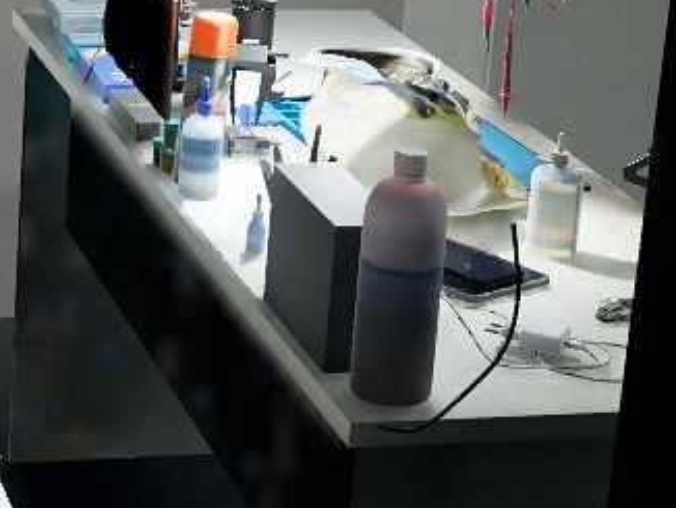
> Along the viewing direction, how far away is the tool roll at (x=142, y=13) (feet)? Format: JSON
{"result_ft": 9.6}
> Hey, which is nearer the camera, the large bottle at (x=411, y=224) or the white squeeze bottle at (x=560, y=237)? Format: JSON
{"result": "large bottle"}
> checking depth order, the surface at (x=419, y=480) or the surface at (x=7, y=480) nearer the camera? Format: JSON
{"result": "surface at (x=419, y=480)"}
> Camera-wise, the surface at (x=266, y=287) or the surface at (x=158, y=453), which is closer? Format: JSON
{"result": "surface at (x=266, y=287)"}
> So how far away from us is the white charger at (x=556, y=345) in this picture (feet)? Format: JSON
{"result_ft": 7.8}
